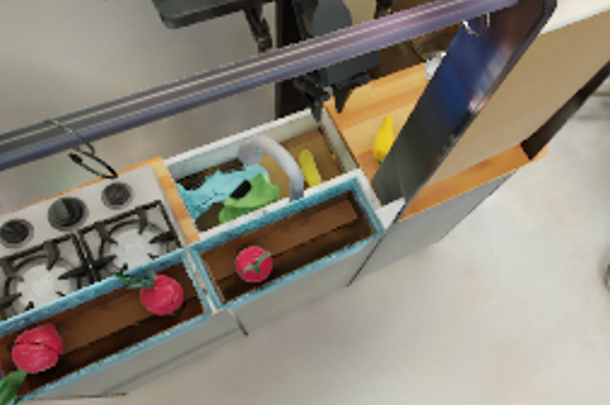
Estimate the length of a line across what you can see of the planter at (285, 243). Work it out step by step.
Actual span ≈ 26.5 cm
Endpoints: (202, 281), (373, 205)
Span in pixels = √((373 - 202)² + (281 - 205)²) = 187 px
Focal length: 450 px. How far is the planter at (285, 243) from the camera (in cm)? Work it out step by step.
Distance = focal length × actual span / span in pixels = 450 × 26.5 / 187 = 63.8 cm
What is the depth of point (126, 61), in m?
1.450
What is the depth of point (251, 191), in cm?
82.7
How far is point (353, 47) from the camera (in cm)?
32.7
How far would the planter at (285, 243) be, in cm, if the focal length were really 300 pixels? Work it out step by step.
Distance = focal length × actual span / span in pixels = 300 × 26.5 / 187 = 42.5 cm
